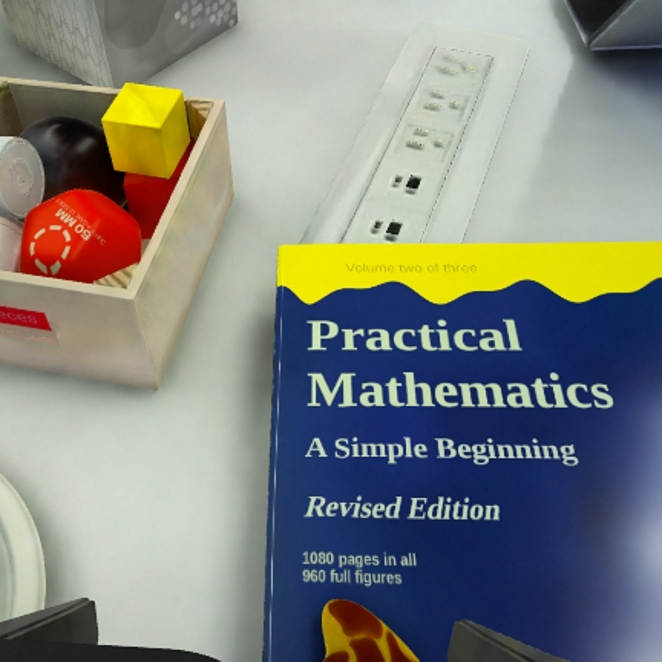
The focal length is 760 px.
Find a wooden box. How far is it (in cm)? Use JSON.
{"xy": [26, 328], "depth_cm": 32.4}
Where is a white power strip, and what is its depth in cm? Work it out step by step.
Location: (389, 181)
Edges: (361, 124), (488, 168)
Span in the image = sqrt((488 - 361)**2 + (168 - 124)**2) = 134 px
Physical span ~ 8.0 cm
Depth = focal length * physical span / span in the image = 760 * 8.0 / 134 = 45.4 cm
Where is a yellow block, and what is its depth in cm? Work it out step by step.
Location: (147, 134)
Edges: (139, 174), (151, 85)
Span in the image = sqrt((151 - 139)**2 + (174 - 85)**2) = 90 px
Physical span ~ 4.1 cm
Depth = focal length * physical span / span in the image = 760 * 4.1 / 90 = 34.6 cm
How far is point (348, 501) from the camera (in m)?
0.26
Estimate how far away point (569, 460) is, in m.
0.26
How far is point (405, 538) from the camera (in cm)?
24.8
